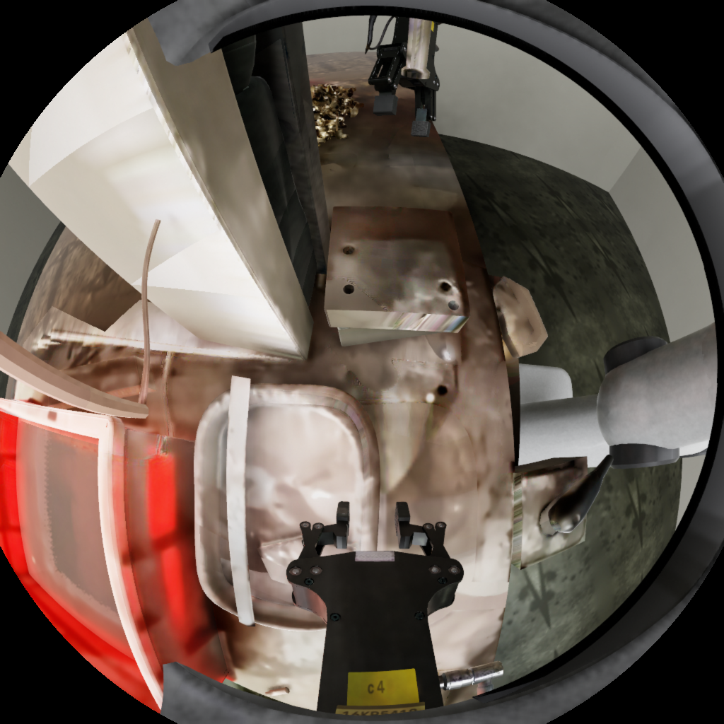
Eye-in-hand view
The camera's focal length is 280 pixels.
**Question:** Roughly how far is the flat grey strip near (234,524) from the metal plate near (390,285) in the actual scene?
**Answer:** 222 mm

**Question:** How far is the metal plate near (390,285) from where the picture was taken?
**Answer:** 210 mm

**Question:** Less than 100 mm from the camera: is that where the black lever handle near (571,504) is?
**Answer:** Nope

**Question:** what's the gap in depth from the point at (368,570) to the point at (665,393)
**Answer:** 42 mm

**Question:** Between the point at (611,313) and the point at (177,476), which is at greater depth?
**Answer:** The point at (611,313)

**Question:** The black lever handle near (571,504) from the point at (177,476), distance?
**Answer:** 344 mm

